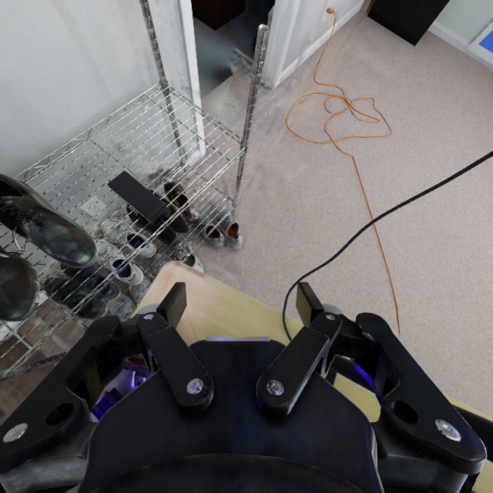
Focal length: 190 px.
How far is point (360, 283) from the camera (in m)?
1.22
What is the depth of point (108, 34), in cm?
54.9
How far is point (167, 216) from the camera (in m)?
0.99
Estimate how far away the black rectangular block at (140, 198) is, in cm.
52.2
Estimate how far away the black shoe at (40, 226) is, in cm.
45.4
